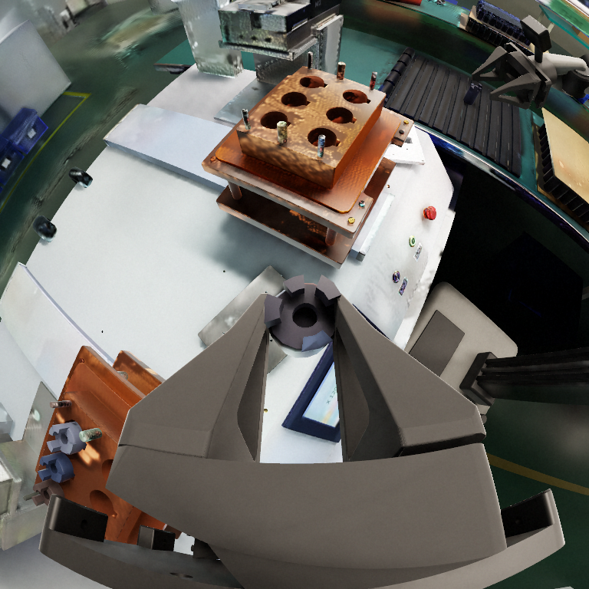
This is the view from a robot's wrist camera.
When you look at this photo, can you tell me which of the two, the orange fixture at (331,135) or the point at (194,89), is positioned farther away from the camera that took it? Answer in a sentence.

The point at (194,89) is further.

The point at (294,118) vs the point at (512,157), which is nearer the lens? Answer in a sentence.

Pretty sure it's the point at (294,118).

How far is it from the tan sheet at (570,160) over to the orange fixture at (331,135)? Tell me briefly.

Straight line: 26.2 inches.

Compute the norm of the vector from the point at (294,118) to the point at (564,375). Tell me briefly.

Just about 28.8 inches.

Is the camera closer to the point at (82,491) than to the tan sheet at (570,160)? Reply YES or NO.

YES

